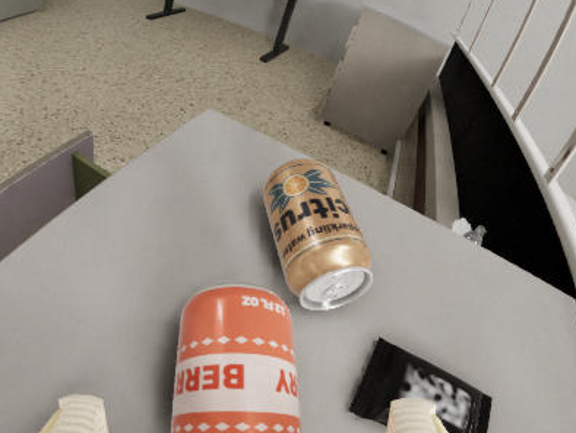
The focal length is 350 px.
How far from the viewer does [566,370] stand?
0.965 ft

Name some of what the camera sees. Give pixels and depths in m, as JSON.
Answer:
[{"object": "orange can", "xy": [313, 258], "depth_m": 0.233}]

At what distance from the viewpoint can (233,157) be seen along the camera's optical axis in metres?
0.37

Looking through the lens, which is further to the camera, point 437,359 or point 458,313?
point 458,313

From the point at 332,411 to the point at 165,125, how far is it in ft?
6.08

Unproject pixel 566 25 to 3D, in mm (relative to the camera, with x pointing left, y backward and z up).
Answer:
(-784, -660, 476)

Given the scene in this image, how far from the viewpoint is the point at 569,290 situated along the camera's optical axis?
1.720ft

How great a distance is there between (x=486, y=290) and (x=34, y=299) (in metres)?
0.42

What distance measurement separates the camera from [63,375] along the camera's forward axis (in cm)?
16.9

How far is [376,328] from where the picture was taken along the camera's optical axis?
0.898ft

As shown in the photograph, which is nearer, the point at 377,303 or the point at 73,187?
the point at 377,303

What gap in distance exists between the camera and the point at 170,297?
0.23 m

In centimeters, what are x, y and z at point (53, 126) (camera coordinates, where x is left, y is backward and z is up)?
(120.4, -149.8, 43.3)

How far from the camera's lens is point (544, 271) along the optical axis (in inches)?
24.74

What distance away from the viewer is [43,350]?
0.567 ft

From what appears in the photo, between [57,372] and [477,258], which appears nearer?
[57,372]

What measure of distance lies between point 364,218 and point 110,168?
1.42 m

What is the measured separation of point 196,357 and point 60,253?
0.14 metres
